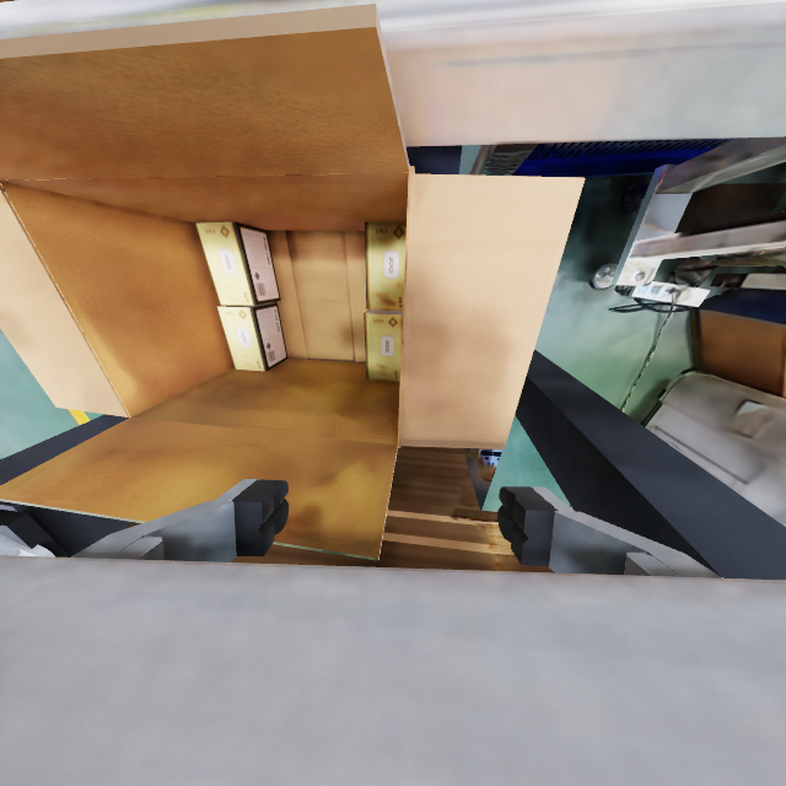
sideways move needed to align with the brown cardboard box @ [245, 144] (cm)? 8.0 cm to the left or so.
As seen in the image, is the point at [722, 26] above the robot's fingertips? Yes.
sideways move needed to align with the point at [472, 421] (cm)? 8.2 cm to the right or so.
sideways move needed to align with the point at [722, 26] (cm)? 11.2 cm to the right or so.
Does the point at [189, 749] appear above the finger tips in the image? No.
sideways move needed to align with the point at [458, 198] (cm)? 4.5 cm to the right or so.
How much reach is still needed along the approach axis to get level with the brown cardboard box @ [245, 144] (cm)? The brown cardboard box @ [245, 144]: 5.5 cm.
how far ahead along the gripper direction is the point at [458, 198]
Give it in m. 0.098 m.
